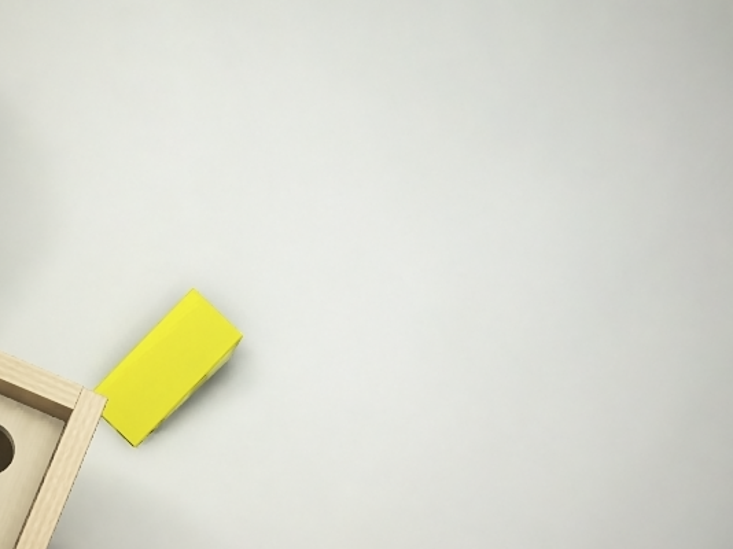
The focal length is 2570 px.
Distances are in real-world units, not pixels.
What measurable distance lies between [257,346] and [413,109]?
143 millimetres

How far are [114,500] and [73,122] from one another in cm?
17.1

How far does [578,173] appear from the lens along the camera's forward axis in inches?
45.69

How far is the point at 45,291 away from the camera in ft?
3.480

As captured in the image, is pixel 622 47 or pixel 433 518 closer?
pixel 433 518

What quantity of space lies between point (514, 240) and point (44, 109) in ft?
0.702

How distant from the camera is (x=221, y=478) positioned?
1048 millimetres

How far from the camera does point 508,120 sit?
1162 mm

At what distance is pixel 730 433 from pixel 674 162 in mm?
133

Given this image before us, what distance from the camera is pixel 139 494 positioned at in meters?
1.035

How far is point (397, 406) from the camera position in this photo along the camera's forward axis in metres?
1.085

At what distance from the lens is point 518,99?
116.8 cm

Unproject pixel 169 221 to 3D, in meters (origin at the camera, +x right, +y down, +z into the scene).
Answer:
(-0.084, -0.022, 1.091)

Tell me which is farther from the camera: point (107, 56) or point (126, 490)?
point (107, 56)

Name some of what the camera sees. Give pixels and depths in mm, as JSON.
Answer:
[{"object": "yellow block", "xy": [161, 358], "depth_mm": 1047}]

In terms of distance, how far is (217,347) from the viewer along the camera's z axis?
41.26 inches

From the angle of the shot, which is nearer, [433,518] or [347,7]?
[433,518]

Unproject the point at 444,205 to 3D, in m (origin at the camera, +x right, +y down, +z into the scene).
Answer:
(0.034, -0.031, 1.133)
